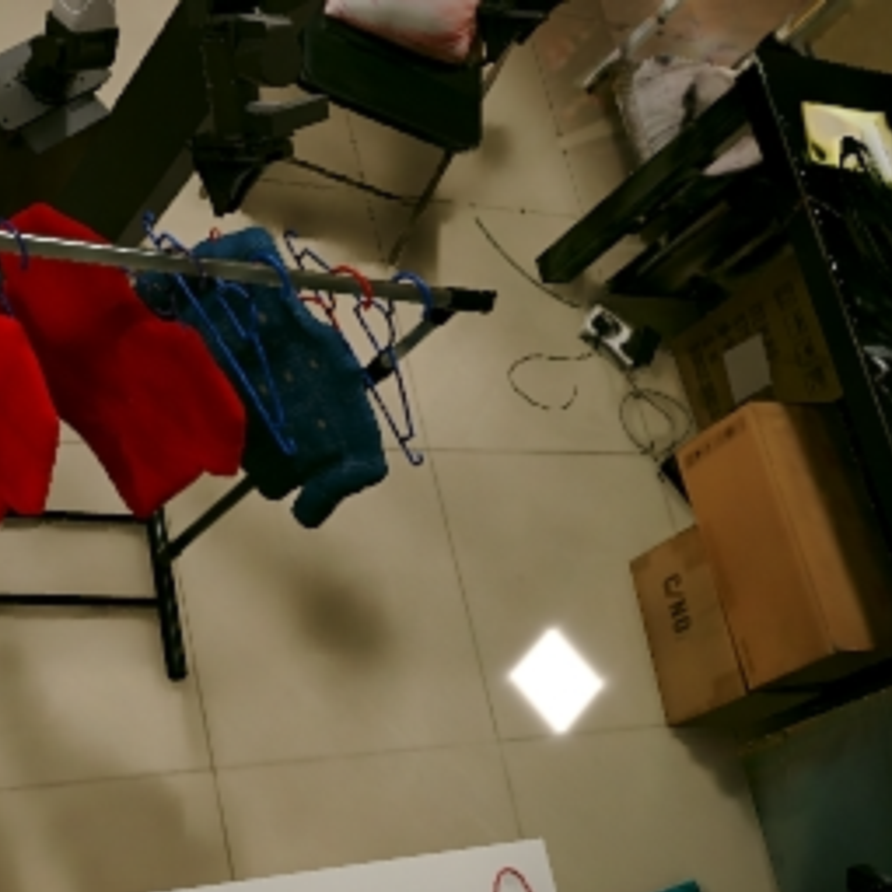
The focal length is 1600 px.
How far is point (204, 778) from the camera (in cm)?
264.2
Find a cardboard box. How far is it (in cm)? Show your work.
Location: (764, 494)
Edge pixels: (748, 402), (839, 678)
Size in pixels = √((839 - 748)² + (678 - 402)²) = 291 px
Real size ≈ 54.7 cm
Distance from the camera = focal length · real size / size in pixels = 1600 · 54.7 / 291 = 300.8 cm
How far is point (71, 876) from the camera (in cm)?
246.7
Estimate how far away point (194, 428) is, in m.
1.976
